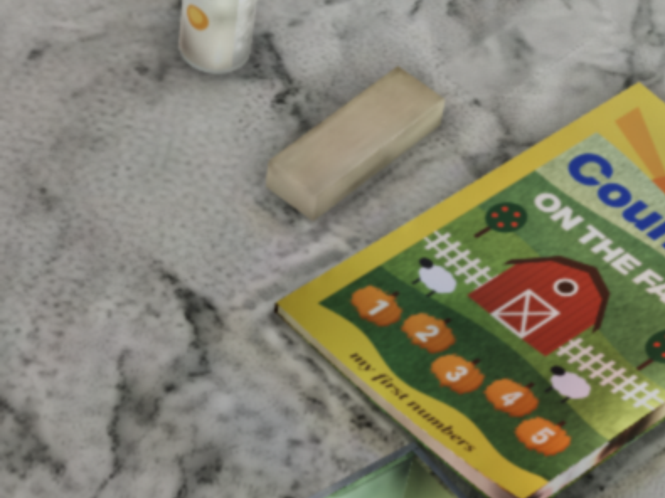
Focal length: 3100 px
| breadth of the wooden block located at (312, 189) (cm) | 2.8 |
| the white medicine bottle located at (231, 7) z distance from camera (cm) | 118.2 |
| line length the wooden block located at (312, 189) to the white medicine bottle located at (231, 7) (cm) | 8.1 |
